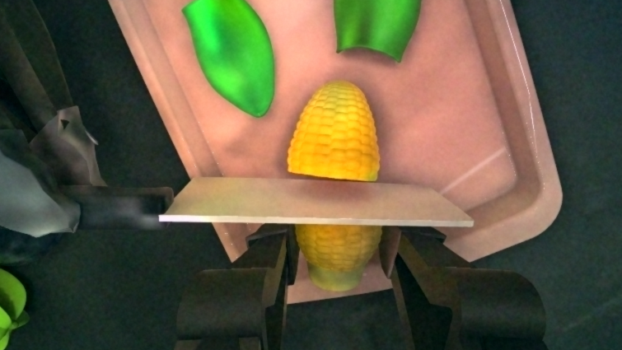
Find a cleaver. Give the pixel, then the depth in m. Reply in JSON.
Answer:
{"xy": [137, 210], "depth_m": 0.113}

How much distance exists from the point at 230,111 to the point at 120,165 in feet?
0.24

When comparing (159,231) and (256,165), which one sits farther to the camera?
(159,231)

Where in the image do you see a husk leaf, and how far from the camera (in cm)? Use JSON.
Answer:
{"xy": [225, 29], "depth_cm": 15.4}

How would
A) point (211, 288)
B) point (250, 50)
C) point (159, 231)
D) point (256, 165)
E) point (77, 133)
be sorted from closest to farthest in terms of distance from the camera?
point (211, 288) → point (77, 133) → point (250, 50) → point (256, 165) → point (159, 231)

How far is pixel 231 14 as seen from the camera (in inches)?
6.07

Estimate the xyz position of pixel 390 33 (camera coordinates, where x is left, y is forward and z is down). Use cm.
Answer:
(-3.1, 14.2, -5.5)

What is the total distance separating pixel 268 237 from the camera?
0.426 feet

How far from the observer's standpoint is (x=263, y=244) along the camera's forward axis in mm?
125

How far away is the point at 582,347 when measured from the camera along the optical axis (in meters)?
0.17

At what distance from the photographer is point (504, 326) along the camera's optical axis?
0.277 ft

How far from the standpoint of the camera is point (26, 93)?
0.392 ft

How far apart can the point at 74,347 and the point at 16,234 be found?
85 millimetres

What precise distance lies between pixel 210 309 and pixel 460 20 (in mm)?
139

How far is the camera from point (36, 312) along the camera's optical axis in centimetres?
23.7

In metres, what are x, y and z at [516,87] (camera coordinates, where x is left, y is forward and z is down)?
(-0.078, 0.139, -0.033)

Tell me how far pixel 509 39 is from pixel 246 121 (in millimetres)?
114

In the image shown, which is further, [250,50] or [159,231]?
[159,231]

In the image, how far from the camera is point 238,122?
0.575 ft
